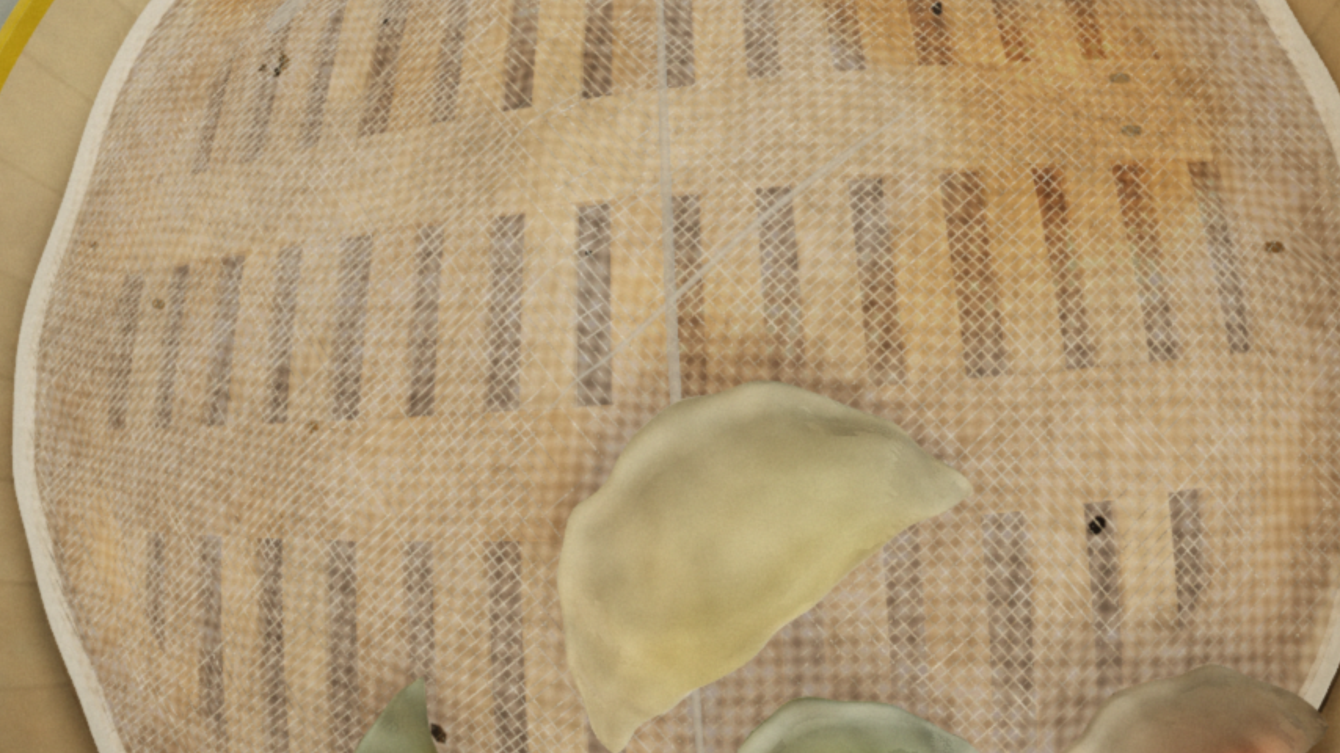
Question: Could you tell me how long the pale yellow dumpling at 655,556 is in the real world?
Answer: About 47 millimeters.

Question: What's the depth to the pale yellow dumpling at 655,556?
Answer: About 86 millimeters.

